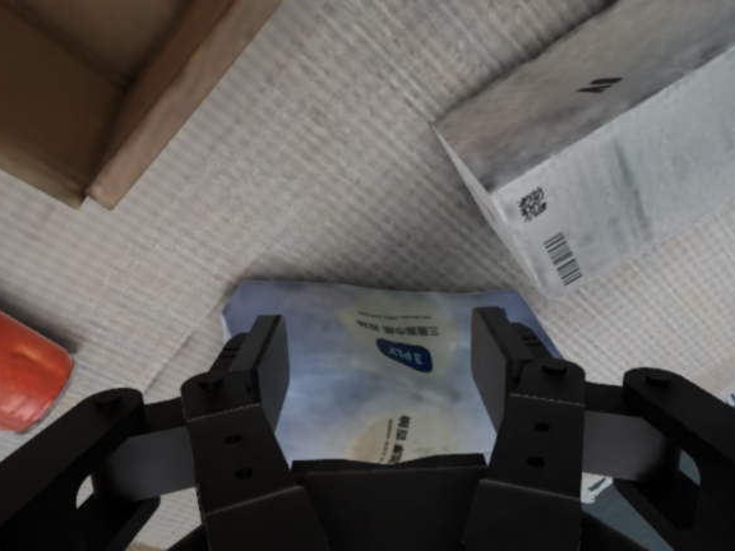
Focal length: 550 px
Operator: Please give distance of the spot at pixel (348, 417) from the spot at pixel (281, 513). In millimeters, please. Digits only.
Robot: 268
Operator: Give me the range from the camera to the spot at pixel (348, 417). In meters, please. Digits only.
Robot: 0.326
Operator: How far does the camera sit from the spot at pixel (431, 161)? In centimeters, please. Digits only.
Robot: 34.8
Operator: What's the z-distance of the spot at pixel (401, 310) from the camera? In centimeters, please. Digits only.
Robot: 37.8
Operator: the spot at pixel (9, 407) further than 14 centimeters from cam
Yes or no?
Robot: yes
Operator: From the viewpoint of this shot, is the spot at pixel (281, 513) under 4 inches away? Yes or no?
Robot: yes
